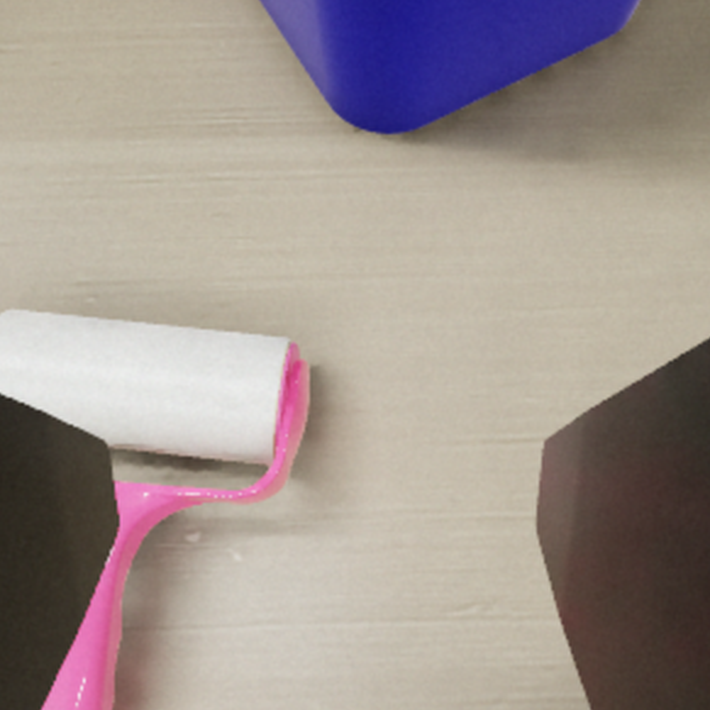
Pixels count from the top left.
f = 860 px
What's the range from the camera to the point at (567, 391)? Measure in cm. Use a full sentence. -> In this image, the depth of the point at (567, 391) is roughly 31.5 cm.
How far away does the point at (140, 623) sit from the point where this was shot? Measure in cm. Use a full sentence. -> The distance from the camera to the point at (140, 623) is 29.0 cm.
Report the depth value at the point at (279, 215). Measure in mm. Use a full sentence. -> From the viewpoint of this photo, the point at (279, 215) is 342 mm away.
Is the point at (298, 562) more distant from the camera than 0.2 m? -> yes
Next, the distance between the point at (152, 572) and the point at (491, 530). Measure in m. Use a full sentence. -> The segment joining the point at (152, 572) and the point at (491, 530) has a length of 0.116 m.
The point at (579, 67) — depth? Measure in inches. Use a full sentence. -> The range from the camera to the point at (579, 67) is 14.3 in.
